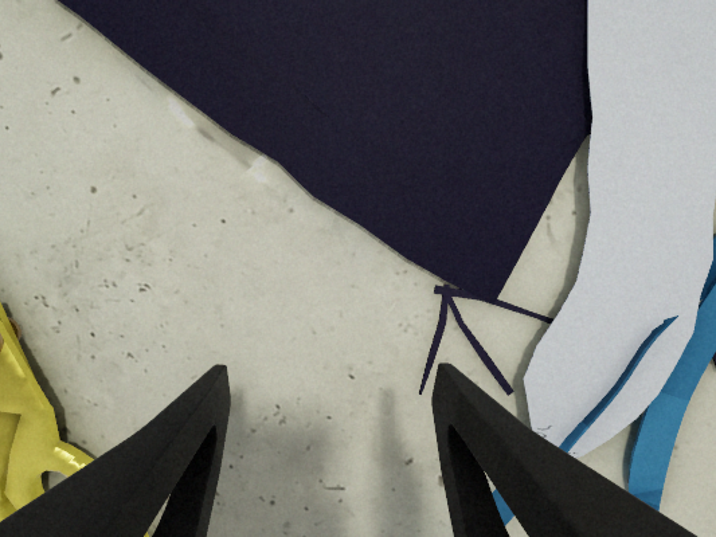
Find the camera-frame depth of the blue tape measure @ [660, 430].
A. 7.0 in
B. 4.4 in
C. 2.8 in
A

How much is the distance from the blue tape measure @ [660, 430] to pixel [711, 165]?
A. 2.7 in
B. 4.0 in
B

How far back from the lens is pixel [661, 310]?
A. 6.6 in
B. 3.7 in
A

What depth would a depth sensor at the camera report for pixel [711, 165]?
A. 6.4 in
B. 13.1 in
A

